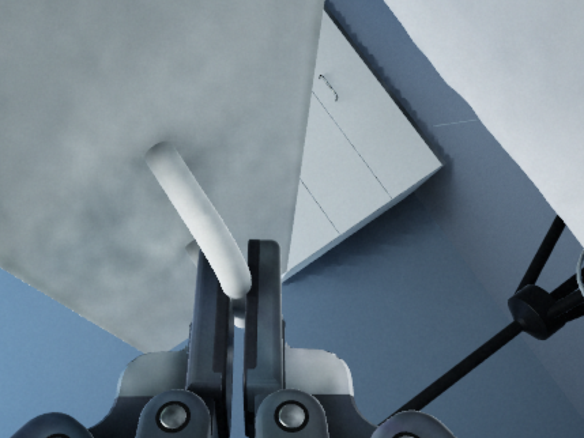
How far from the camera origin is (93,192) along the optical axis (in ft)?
0.382

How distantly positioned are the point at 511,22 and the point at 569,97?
0.221ft

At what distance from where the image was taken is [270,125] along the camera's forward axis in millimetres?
143

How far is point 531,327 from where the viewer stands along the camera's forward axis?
96.0 cm

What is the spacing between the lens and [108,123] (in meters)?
0.100

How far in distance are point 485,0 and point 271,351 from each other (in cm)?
42.1

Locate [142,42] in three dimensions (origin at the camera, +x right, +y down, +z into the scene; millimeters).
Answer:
(-21, -25, 89)

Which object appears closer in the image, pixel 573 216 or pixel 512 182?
pixel 573 216

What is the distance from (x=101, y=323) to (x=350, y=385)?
102 millimetres

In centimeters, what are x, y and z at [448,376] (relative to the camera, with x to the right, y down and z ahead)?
(23.2, 23.4, 94.0)

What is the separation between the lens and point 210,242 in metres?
0.112

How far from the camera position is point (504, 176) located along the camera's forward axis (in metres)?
2.016

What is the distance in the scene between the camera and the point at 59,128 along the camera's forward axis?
0.305 ft

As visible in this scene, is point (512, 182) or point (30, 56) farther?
point (512, 182)

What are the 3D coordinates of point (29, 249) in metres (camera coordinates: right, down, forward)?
(-0.051, 0.006, 0.119)

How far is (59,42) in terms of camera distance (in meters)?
0.078

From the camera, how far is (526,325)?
964mm

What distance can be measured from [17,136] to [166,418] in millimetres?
50

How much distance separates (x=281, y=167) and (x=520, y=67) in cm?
36.2

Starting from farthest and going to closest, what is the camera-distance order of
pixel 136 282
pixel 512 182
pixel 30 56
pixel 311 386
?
pixel 512 182, pixel 136 282, pixel 311 386, pixel 30 56

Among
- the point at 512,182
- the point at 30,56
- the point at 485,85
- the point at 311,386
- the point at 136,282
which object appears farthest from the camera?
the point at 512,182

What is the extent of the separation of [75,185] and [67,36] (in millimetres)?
38

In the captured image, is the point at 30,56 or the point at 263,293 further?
the point at 263,293
